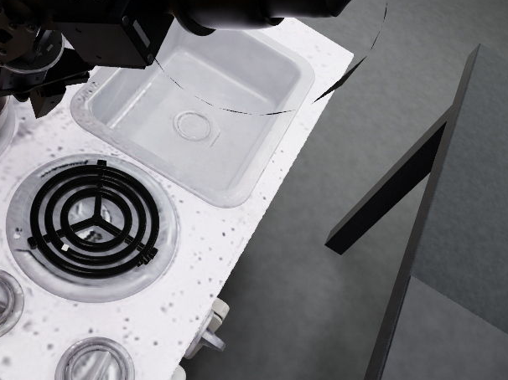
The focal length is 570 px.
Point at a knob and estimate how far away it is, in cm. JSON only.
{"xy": [98, 377], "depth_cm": 38.9}
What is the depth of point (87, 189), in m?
0.464
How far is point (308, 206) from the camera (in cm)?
119.6
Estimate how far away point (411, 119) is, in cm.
145.6
